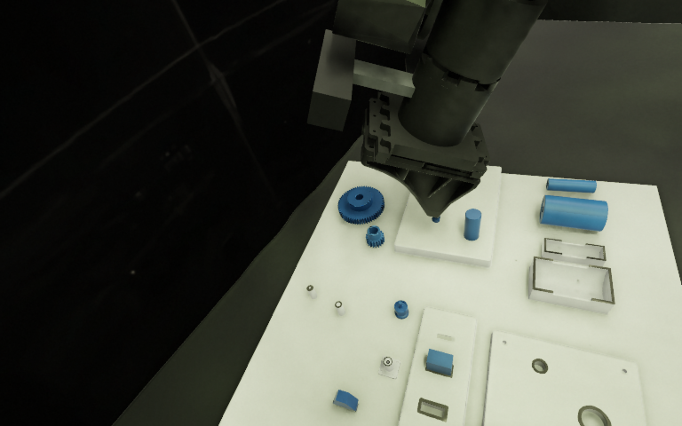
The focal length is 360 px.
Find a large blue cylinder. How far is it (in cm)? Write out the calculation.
Location: (579, 215)
Edges: (572, 228), (575, 198)
Span in the image = √((575 - 572)² + (228 - 198)²) = 30 px
Real span ≈ 3.2 cm
Distance from the camera = focal length · real span / span in the image = 360 · 3.2 / 30 = 38.4 cm
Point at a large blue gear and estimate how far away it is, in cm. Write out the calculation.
Location: (354, 203)
Edges: (338, 209), (384, 200)
Span in the image = √((384 - 338)² + (209 - 200)²) = 47 px
Real span ≈ 6.2 cm
Distance from the camera = focal length · real span / span in the image = 360 · 6.2 / 47 = 47.5 cm
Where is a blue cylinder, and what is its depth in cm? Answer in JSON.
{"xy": [472, 215], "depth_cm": 37.8}
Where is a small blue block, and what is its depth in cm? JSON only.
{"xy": [341, 398], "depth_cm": 30.7}
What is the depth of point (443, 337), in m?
0.34
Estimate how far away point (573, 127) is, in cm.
51.7
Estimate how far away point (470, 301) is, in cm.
36.8
